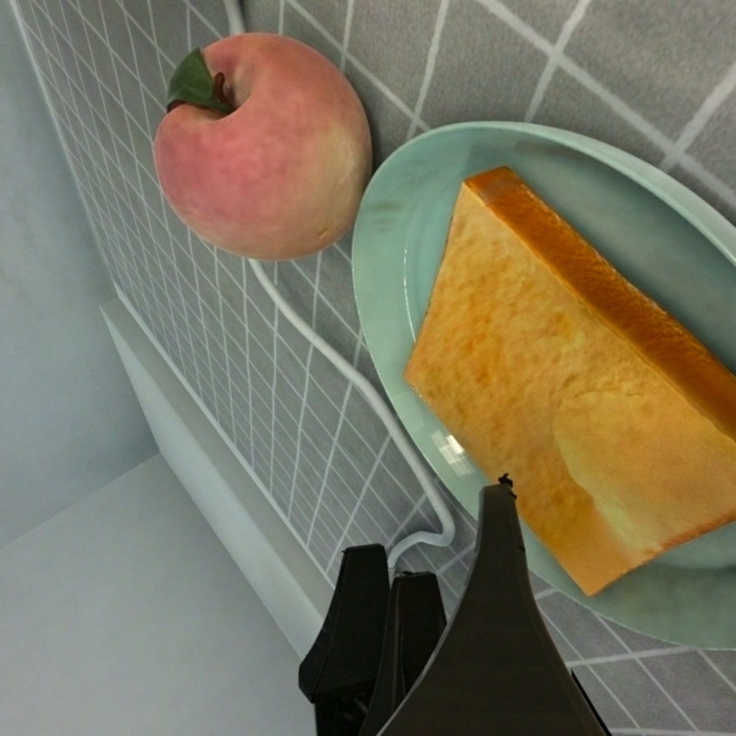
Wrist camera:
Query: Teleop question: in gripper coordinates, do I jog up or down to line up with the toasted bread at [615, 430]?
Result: Down
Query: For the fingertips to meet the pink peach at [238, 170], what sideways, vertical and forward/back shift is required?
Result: Left 3.8 in, up 2.1 in and forward 3.9 in
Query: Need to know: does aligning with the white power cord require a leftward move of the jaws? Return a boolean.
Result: True
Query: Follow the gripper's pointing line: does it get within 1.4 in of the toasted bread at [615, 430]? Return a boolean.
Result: True
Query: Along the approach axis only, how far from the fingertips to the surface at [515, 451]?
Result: About 3.8 in
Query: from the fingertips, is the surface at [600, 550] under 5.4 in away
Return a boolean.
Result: True
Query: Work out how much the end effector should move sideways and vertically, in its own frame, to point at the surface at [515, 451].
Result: Left 0.2 in and down 1.6 in
